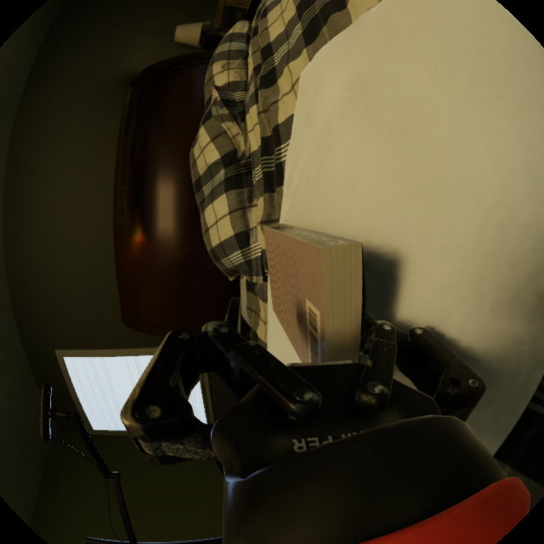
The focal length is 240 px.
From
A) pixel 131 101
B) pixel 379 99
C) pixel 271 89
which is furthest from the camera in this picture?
pixel 131 101

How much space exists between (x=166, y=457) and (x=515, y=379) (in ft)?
0.618

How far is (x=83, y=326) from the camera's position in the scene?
140.9 centimetres

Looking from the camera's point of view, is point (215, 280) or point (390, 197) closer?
point (390, 197)

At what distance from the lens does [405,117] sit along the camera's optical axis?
126mm

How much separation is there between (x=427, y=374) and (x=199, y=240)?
124.3cm

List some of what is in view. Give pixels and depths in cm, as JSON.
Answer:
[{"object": "book", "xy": [329, 320], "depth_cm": 12.7}]

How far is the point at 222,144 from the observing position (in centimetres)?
76.5

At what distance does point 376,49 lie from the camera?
12.8cm

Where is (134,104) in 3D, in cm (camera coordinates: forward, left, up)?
(108.3, 85.1, 104.1)

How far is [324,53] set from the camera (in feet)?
0.632

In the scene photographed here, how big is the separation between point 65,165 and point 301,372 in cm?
198.9

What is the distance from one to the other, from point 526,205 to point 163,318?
146.7 centimetres

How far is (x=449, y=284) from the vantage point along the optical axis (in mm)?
116

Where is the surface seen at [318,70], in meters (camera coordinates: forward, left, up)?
(0.198, -0.051, 0.220)

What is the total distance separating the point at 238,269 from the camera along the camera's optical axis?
852mm

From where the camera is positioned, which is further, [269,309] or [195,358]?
[269,309]

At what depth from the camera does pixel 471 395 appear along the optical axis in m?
0.066
